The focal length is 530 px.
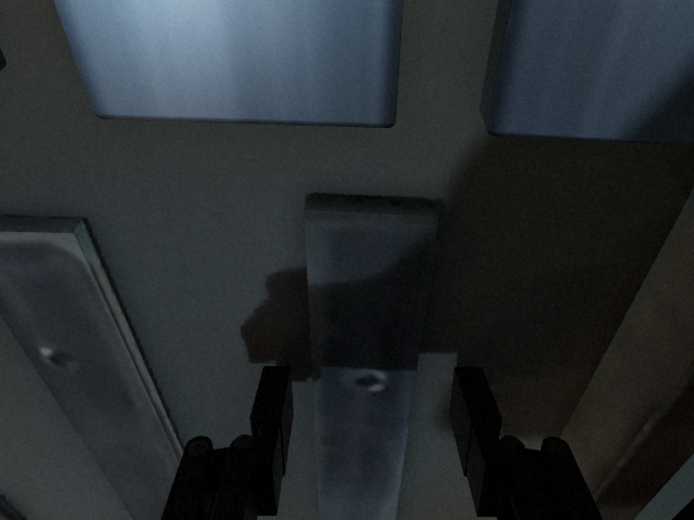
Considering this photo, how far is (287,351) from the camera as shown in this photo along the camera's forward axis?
0.15 m

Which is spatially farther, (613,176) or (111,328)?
(111,328)

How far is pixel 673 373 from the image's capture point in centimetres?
12.2

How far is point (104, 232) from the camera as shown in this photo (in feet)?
0.39

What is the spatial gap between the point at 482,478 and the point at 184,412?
98mm

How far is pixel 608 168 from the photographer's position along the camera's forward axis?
0.11 metres

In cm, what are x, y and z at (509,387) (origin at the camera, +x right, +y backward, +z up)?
(5.0, -16.2, -3.9)

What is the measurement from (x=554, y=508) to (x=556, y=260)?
0.178 ft

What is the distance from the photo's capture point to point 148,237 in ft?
0.40

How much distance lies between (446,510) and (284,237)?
161 millimetres

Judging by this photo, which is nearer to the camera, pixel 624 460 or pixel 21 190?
pixel 21 190

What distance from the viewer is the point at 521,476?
0.11 meters

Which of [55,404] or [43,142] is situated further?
[55,404]

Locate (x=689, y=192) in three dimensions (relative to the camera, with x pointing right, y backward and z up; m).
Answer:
(0.073, -0.113, 0.014)

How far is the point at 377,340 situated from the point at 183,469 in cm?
5.5

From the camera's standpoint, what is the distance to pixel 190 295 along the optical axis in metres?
0.13

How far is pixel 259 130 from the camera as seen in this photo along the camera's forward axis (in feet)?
0.34
